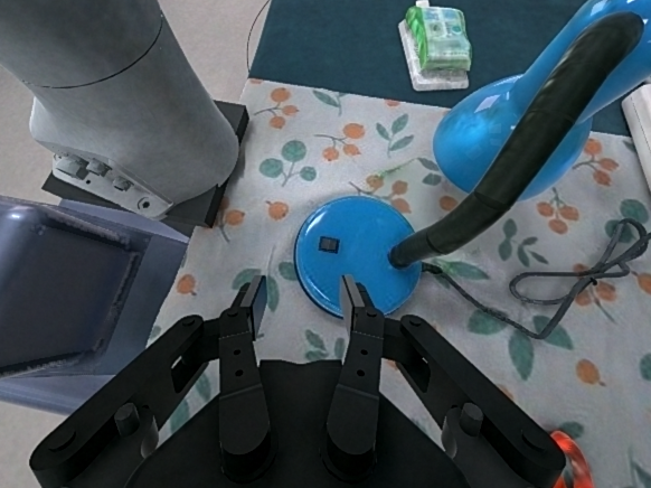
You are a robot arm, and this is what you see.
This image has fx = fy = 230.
What's the distance from my viewpoint to the black power cord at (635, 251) (mm)?
255
What two moves in the plane at right angles to the fingers would put the TCP in line with the green tissue pack at (444, 26) (mm)?
right: 209, then up: 271
Compute the left/right, up/down and forward/back components of the move to point (625, 367), in the hand frame. Report lengths in mm.
right: 338, then down: 126, then forward: 55
Up or down in the image to point at point (171, 305)?
down
Tell me whether the blue desk lamp at (381, 247) is left or right of the end effector.
right
